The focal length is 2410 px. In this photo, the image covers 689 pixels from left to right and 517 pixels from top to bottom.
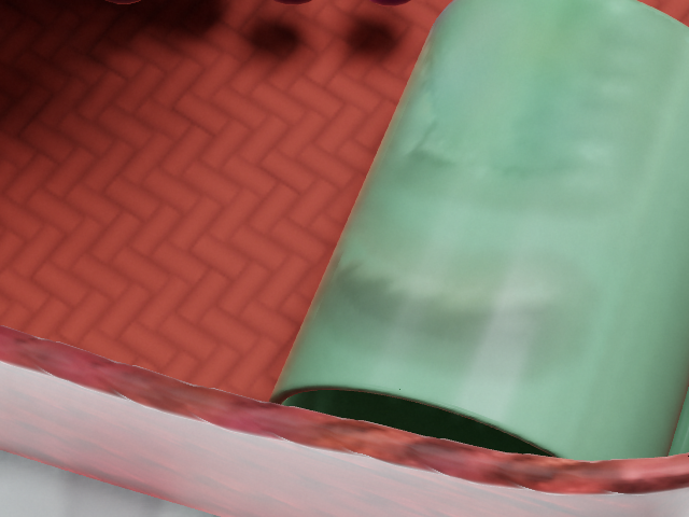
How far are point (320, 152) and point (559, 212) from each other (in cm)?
11.7

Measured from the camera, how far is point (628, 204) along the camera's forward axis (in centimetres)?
51.7

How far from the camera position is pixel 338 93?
621 mm

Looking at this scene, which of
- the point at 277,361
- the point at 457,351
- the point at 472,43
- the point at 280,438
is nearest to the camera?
the point at 280,438

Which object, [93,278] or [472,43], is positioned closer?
[472,43]

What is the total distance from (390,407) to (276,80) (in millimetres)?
99

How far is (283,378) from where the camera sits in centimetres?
52.4

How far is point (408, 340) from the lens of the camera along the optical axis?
1.645 ft

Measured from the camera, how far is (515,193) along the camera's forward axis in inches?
20.20

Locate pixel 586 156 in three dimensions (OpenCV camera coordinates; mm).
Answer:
(52, -22, 517)

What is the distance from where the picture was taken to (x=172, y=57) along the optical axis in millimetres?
628

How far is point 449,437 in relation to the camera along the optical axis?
57.8 centimetres

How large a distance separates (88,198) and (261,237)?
4.6 cm

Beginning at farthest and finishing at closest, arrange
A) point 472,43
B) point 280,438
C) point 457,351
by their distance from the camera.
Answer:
1. point 472,43
2. point 457,351
3. point 280,438

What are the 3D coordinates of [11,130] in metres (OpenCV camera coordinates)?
(-0.086, -0.033, 0.623)

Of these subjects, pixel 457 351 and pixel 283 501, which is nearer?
pixel 457 351

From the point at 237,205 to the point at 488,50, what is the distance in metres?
0.101

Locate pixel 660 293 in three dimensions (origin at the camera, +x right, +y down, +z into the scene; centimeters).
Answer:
(6.8, 0.8, 51.8)

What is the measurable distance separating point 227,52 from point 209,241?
54mm

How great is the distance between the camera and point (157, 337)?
59.8 cm

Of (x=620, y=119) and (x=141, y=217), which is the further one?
(x=141, y=217)

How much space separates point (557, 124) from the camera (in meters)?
0.520

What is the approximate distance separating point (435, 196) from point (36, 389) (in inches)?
3.74
